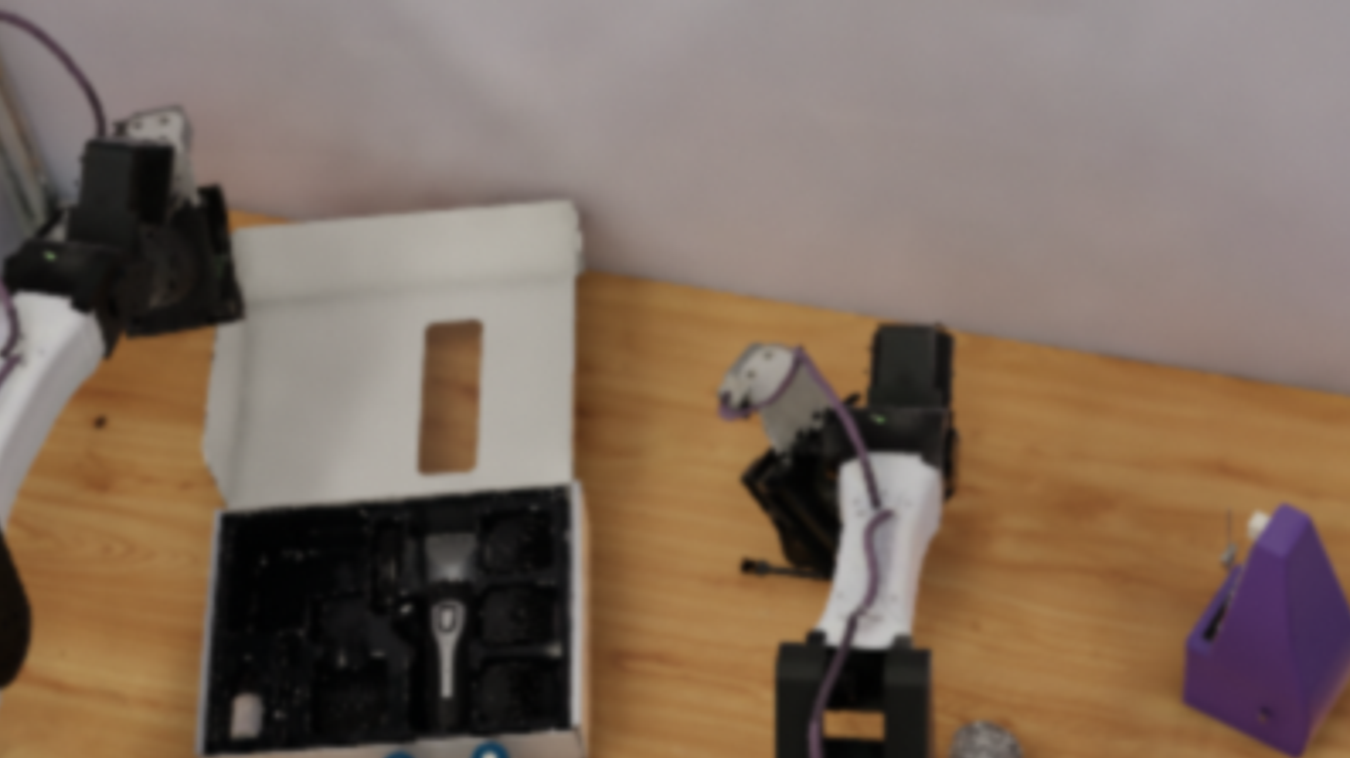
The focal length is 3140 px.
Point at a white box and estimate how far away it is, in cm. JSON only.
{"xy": [443, 365], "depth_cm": 241.2}
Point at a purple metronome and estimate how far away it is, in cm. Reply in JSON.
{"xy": [1280, 627], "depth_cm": 210.2}
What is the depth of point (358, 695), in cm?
224.6
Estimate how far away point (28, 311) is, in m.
2.039
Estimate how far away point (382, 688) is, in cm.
225.2
